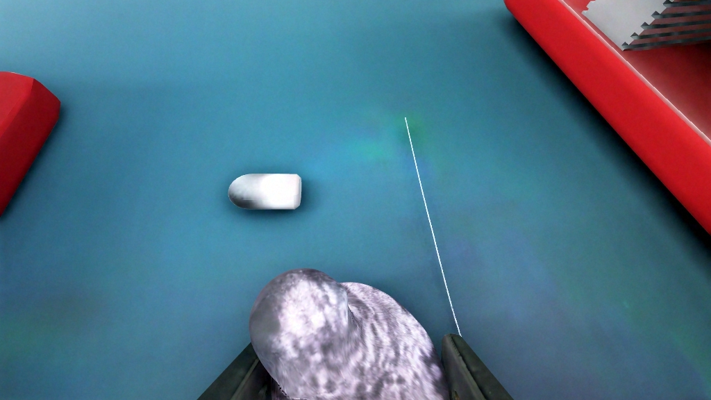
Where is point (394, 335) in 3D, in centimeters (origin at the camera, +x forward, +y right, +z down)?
(8.9, 1.3, 4.3)

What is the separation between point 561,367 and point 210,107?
0.747 feet

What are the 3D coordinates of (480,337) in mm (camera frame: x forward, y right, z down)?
(122, 55, 61)

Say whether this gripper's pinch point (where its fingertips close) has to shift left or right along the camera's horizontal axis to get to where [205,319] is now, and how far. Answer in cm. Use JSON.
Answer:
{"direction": "left", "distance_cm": 6.6}

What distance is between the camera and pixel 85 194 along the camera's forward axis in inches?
5.53

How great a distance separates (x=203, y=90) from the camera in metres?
0.179

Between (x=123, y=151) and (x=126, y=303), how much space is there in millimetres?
85

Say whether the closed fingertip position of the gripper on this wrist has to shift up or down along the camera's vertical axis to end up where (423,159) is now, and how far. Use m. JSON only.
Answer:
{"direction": "up", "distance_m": 0.073}

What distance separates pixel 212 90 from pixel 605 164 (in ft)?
0.832

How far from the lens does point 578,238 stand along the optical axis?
0.486ft

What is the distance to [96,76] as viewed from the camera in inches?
7.01

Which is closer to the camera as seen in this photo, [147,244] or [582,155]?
[147,244]

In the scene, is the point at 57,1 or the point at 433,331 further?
the point at 57,1

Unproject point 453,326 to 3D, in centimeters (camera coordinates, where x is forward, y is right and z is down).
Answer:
(12.4, 4.4, 5.7)

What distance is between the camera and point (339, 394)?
0.225 feet

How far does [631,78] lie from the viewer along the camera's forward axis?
0.499 feet

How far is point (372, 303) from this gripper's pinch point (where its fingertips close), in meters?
0.014

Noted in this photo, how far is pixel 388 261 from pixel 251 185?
76mm

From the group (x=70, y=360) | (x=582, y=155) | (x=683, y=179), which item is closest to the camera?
(x=70, y=360)

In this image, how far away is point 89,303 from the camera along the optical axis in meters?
0.118

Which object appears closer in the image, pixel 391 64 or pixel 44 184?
pixel 44 184

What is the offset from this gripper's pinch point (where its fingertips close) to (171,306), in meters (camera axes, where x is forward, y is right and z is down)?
(0.025, -0.081, -0.003)

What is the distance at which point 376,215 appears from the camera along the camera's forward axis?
14.6cm

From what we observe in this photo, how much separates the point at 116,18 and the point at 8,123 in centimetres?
12.2

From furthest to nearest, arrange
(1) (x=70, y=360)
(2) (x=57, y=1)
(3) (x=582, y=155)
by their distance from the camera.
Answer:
1. (2) (x=57, y=1)
2. (3) (x=582, y=155)
3. (1) (x=70, y=360)

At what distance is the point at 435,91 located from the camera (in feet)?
0.635

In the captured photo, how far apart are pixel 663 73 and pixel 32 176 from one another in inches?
14.87
